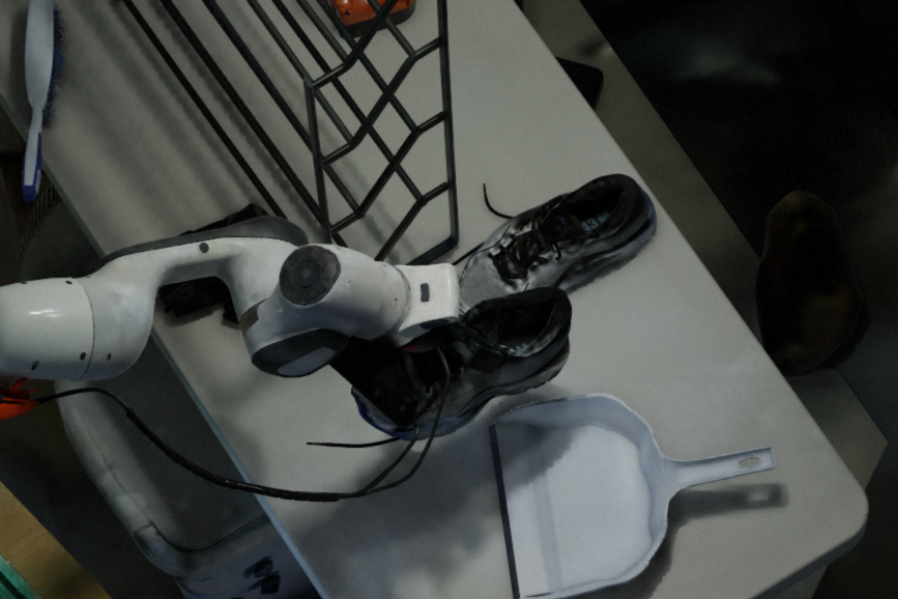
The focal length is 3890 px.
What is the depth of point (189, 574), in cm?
495.3
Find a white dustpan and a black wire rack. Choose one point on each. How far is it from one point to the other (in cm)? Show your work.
White dustpan: at (590, 526), depth ~ 466.3 cm
Black wire rack: at (419, 203), depth ~ 462.3 cm
Difference across the image ~ 43.5 cm
Depth difference = 466.3 - 462.3 = 4.0 cm
Straight-line distance = sqrt(difference across the image**2 + depth difference**2) = sqrt(43.5**2 + 4.0**2) = 43.7 cm
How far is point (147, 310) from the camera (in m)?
4.17
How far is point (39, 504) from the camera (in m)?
5.61
